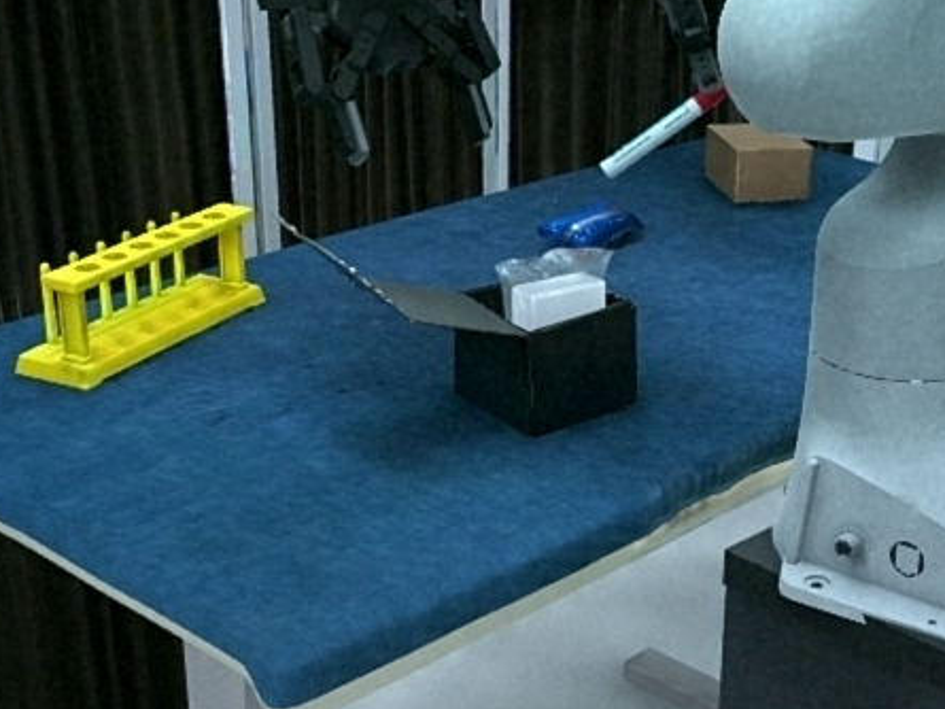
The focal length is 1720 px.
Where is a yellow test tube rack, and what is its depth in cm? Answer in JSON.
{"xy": [119, 330], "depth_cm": 143.0}
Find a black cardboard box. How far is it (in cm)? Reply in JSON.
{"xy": [572, 378], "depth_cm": 130.0}
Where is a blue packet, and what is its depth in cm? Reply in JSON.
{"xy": [578, 232], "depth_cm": 169.0}
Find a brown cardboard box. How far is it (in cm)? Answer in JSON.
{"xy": [748, 160], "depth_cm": 187.2}
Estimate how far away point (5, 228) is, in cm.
159.8
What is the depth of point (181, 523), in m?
1.153
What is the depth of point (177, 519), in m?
1.159
